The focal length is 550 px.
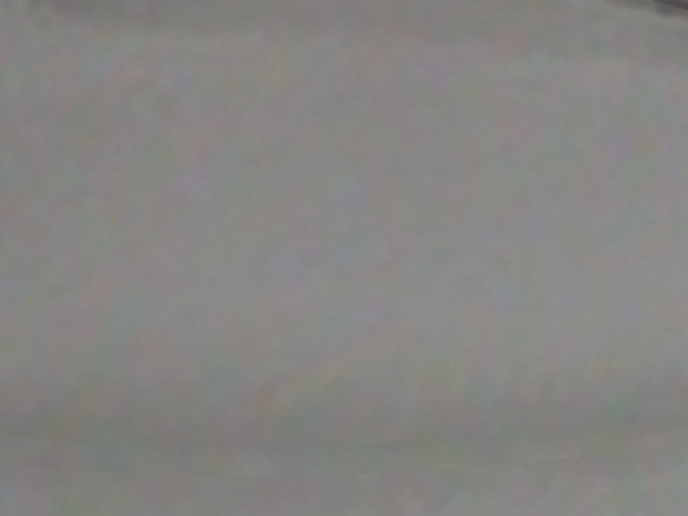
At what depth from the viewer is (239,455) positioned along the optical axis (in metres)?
0.07

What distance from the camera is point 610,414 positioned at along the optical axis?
2.74 inches

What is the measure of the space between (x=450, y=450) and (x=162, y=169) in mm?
52

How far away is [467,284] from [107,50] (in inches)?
2.33

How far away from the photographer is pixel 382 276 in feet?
0.22

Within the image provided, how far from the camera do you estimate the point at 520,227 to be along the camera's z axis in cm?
7.0

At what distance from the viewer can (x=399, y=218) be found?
6.9cm

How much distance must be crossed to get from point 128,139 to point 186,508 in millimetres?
47

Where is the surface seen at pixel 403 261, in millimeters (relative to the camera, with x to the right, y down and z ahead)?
(7, 0, 69)

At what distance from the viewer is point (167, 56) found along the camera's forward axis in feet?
0.23

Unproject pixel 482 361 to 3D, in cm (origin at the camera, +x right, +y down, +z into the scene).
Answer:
(1.8, 1.3, 6.8)

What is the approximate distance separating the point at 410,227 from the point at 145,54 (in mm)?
43

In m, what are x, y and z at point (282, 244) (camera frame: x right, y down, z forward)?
(-0.008, -0.002, 0.068)

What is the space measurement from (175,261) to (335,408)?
0.03 m

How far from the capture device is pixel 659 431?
6.8 cm

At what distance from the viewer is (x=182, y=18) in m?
0.07

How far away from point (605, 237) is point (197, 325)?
55mm

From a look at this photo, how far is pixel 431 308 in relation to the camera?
0.07 metres
